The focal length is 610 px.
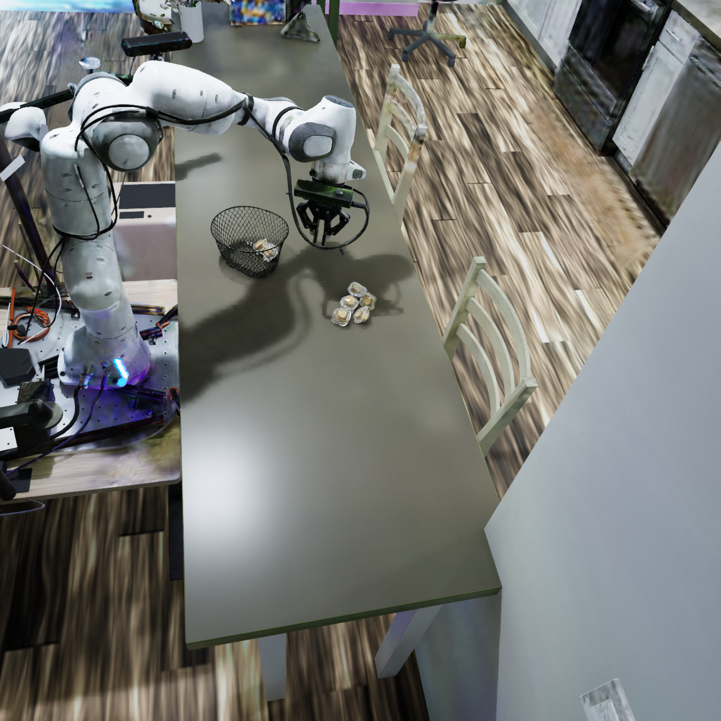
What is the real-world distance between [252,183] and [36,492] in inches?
41.47

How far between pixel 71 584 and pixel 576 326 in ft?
7.720

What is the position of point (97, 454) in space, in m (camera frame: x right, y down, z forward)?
(-0.629, 0.225, 1.451)

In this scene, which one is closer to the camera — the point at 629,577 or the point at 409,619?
the point at 629,577

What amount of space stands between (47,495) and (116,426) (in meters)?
0.211

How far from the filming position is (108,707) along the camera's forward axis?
175.9cm

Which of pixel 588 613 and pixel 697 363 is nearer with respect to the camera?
pixel 697 363

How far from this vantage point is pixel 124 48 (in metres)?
1.455

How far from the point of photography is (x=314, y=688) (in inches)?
72.47

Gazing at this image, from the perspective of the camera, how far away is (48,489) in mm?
1386

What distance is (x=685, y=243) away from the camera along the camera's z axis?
23.99 inches

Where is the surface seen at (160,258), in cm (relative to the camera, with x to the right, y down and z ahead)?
(-76.5, -38.9, 232.3)

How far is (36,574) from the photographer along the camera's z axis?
196.8 centimetres

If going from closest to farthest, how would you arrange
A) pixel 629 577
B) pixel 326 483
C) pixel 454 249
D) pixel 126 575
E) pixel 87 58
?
pixel 629 577, pixel 326 483, pixel 87 58, pixel 126 575, pixel 454 249

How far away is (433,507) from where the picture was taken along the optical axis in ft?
4.108

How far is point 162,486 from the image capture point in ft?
7.209

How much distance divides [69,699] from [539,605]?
1.484 meters

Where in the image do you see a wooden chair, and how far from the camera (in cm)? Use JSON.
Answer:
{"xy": [507, 410], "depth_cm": 151.4}
